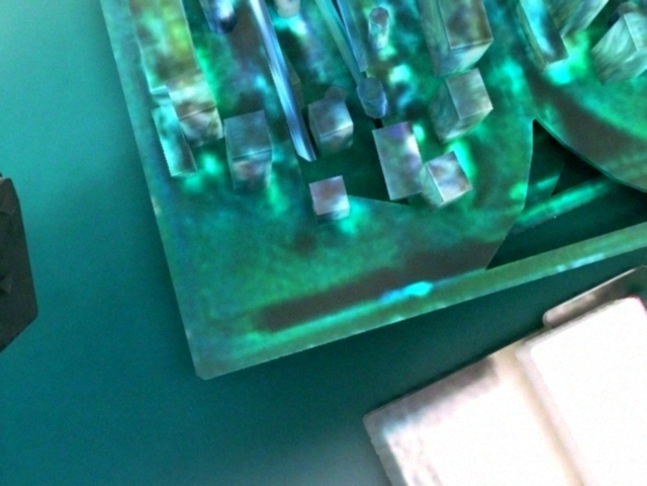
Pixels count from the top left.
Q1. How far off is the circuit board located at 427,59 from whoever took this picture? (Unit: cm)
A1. The depth is 15.0 centimetres.

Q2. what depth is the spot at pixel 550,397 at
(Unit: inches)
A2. Maybe 5.6 inches.

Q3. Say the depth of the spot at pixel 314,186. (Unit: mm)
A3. Maybe 139 millimetres.

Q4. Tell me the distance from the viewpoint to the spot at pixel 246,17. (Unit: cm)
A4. It's roughly 15.4 centimetres from the lens.

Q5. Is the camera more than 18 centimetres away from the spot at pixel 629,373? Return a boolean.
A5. false

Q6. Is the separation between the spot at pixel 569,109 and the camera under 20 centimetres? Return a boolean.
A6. true

